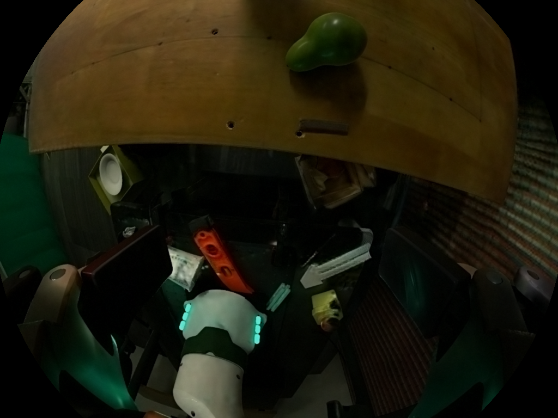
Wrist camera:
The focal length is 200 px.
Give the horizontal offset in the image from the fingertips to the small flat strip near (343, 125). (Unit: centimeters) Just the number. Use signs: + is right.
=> 7.8
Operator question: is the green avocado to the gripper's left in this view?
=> no
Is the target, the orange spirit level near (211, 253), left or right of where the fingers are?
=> left
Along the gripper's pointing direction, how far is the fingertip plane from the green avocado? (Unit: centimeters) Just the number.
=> 10.8
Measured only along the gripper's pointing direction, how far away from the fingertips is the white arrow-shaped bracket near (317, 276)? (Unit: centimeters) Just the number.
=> 26.9
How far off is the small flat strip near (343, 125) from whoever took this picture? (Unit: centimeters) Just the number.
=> 21.2
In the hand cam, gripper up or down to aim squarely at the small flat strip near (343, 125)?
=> up
